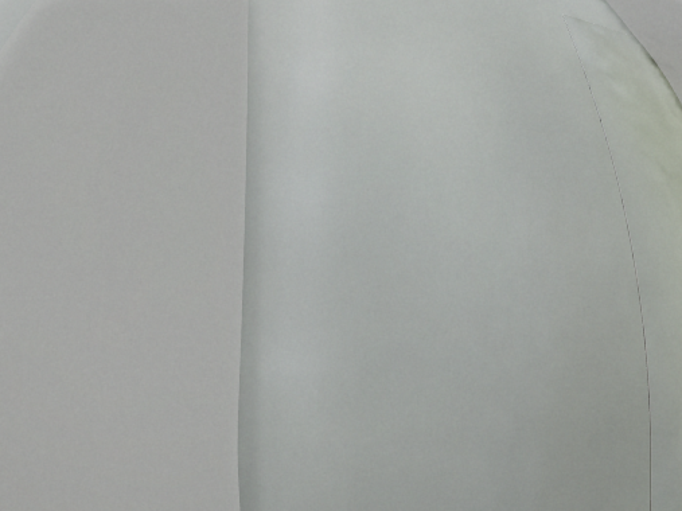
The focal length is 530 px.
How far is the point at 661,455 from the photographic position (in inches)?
3.64

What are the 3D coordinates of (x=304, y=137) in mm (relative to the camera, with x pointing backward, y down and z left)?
(-116, -26, 8)

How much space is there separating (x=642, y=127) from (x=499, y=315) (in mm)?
99

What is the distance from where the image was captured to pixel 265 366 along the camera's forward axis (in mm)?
86

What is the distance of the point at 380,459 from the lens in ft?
0.27

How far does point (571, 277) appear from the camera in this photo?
0.364 feet

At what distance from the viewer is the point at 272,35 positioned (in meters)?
0.14

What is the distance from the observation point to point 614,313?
4.28 inches

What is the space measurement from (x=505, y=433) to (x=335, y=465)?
3.1cm

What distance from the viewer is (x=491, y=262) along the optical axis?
0.11 meters

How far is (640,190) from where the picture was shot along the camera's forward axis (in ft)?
0.44

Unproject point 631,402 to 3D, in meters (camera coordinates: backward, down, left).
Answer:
(-0.098, 0.029, -0.062)

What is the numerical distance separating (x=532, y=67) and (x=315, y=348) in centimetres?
11.7

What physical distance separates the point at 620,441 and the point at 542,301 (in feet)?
0.11

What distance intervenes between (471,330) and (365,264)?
0.02 meters

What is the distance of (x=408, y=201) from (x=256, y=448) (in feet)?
0.20

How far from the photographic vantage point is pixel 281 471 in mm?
77

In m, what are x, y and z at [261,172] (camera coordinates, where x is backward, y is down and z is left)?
(-0.108, -0.017, 0.016)
